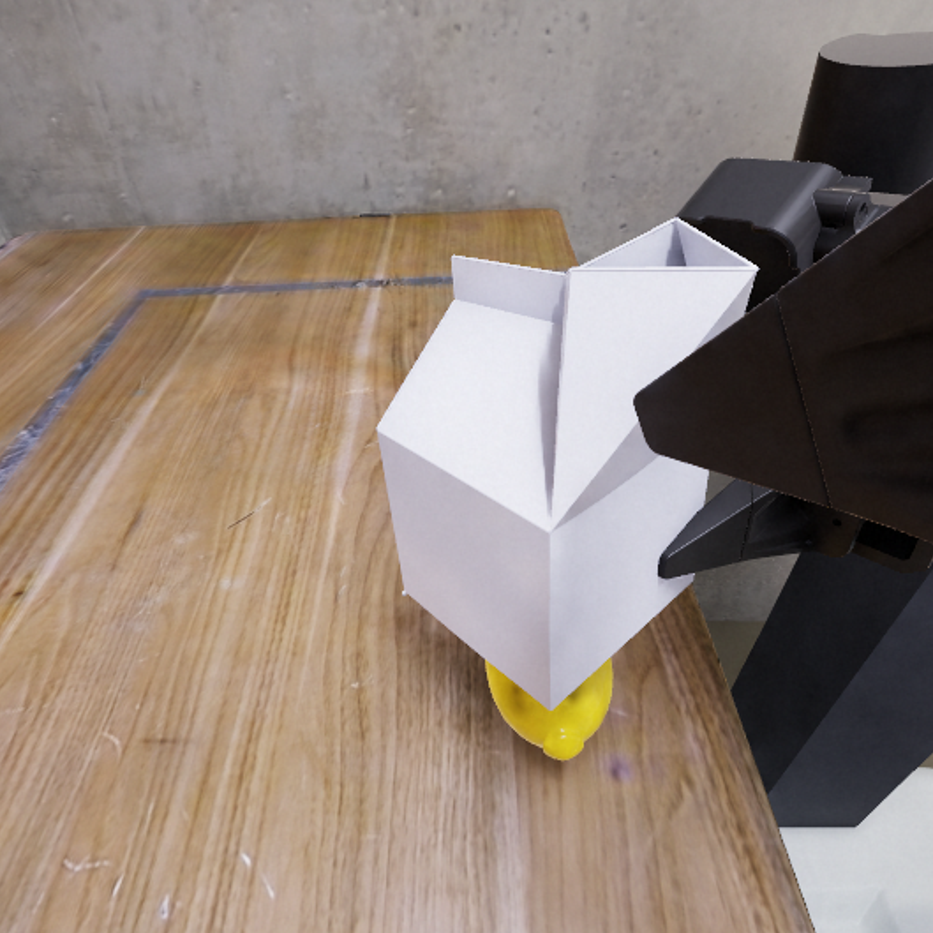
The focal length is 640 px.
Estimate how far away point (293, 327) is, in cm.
63.5
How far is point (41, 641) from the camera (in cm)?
36.5
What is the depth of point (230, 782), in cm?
29.9
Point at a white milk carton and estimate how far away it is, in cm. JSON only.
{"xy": [538, 572], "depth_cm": 17.1}
